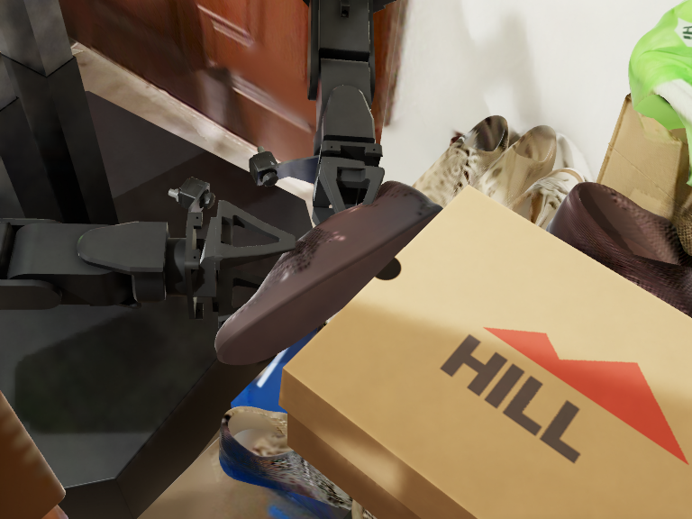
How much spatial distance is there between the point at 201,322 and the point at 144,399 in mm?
144

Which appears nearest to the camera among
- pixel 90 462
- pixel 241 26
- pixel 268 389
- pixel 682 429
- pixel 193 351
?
pixel 682 429

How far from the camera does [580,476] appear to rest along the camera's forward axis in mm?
443

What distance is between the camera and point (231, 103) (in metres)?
1.667

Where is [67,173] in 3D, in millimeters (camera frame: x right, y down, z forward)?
(-390, -120, 1075)

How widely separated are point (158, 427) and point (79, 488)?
12.2 centimetres

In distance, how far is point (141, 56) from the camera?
1.772 meters

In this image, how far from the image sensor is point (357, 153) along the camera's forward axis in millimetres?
814

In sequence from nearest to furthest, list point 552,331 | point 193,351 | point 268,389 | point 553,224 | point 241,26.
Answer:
point 552,331, point 553,224, point 268,389, point 193,351, point 241,26

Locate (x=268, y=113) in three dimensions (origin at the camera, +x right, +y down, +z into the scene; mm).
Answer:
(-161, -306, 1604)

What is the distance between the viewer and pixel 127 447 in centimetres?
101.9

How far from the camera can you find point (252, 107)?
162.8 cm

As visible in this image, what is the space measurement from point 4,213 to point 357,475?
740 millimetres

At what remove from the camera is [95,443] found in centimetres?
101.9

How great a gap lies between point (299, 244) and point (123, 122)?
2.537 feet

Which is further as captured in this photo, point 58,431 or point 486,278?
point 58,431

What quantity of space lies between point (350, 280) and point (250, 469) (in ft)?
0.769

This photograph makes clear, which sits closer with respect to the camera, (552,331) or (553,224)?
(552,331)

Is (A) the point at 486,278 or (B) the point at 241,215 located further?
(B) the point at 241,215

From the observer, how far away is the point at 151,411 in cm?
105.2

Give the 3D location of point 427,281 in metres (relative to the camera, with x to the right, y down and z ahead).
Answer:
(0.055, 0.015, 0.521)

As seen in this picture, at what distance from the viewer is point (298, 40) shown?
55.40 inches

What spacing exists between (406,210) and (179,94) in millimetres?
1133
